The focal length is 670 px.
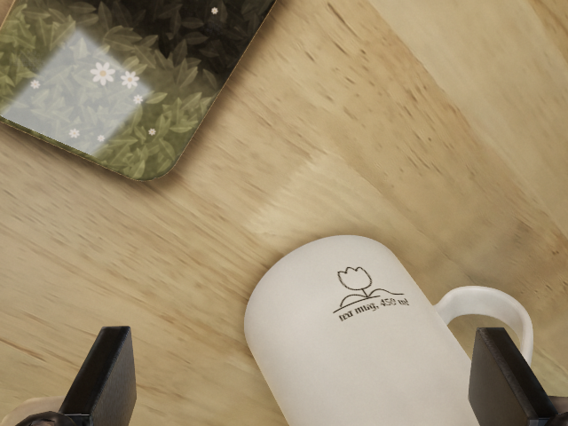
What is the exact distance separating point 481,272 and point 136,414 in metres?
0.191

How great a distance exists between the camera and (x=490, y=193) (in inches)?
13.05

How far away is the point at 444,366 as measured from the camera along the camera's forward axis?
0.244 meters

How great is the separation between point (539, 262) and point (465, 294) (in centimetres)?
7.3

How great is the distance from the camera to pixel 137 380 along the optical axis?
0.315m

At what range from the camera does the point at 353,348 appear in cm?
25.4

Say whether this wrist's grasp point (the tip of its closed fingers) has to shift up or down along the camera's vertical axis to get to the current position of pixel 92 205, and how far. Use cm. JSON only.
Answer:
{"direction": "up", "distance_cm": 3.6}

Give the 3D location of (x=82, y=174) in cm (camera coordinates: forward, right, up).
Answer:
(25.8, -7.7, 1.5)

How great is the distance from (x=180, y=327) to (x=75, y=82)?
0.420 feet

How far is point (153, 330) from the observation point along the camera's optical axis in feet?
1.000

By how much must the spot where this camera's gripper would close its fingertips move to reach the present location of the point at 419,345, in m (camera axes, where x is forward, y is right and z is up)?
(0.070, 0.046, -0.017)

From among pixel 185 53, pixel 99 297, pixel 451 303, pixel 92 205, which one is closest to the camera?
pixel 185 53

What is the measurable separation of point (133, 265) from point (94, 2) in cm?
11.2

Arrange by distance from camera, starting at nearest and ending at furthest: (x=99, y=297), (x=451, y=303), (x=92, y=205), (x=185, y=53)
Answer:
(x=185, y=53)
(x=92, y=205)
(x=99, y=297)
(x=451, y=303)

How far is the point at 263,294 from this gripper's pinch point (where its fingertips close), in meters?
0.122

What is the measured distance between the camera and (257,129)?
27.3 cm

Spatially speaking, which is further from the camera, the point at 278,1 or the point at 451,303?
the point at 451,303

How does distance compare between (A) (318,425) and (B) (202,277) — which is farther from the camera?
(B) (202,277)

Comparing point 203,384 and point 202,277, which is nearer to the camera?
point 202,277

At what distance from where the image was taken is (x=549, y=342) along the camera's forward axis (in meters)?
0.405

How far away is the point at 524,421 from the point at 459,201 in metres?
0.204

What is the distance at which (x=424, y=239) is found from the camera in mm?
332

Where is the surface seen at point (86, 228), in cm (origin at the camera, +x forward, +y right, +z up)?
(27.0, -7.9, -0.6)

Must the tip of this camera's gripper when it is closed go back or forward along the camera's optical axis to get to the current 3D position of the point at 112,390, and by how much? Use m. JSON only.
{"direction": "back", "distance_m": 0.035}

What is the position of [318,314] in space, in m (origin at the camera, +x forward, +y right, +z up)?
(0.273, 0.014, -0.041)

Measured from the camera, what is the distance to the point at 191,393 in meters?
0.331

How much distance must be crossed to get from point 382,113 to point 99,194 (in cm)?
12.3
